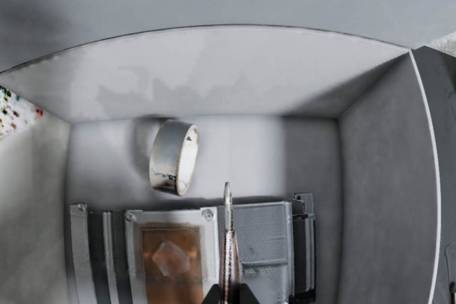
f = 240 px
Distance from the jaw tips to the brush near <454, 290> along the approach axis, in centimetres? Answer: 2.0 centimetres
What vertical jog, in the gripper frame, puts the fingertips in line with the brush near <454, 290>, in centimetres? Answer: 6.8 centimetres down
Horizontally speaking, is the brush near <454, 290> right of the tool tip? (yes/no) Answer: yes
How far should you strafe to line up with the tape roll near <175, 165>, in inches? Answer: 1.2 inches to the left
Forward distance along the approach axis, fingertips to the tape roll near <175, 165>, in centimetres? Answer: 4.1 centimetres
